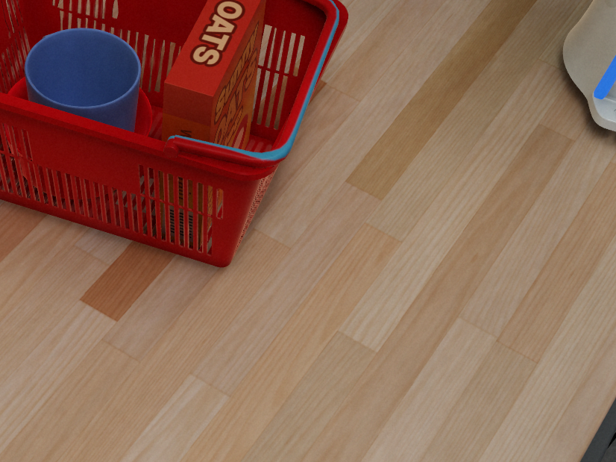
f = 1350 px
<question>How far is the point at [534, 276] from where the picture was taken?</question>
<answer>about 110.2 centimeters</answer>
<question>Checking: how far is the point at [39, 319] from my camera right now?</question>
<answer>about 101.7 centimeters</answer>
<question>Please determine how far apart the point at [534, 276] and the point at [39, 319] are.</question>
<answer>about 39.7 centimeters</answer>
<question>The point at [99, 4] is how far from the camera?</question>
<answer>about 112.1 centimeters</answer>
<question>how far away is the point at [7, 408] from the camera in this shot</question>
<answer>about 96.4 centimeters</answer>
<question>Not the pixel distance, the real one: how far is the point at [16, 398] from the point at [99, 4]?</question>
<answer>about 34.5 centimeters</answer>
